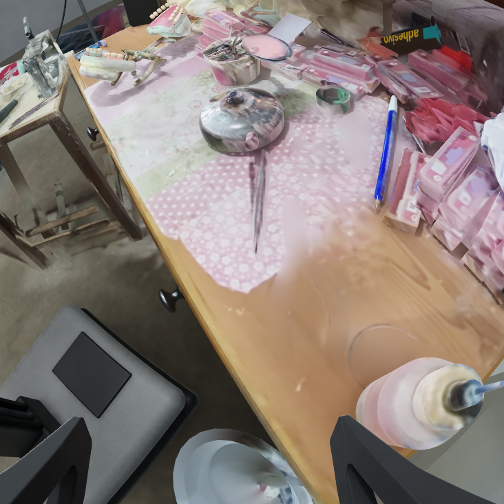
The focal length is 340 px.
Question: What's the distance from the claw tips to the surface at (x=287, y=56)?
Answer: 0.297 metres

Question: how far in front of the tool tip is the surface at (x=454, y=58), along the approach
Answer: 0.243 metres

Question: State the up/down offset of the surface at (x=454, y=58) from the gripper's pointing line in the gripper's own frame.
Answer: 0.168 metres up

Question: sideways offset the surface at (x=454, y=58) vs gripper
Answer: 0.269 metres right

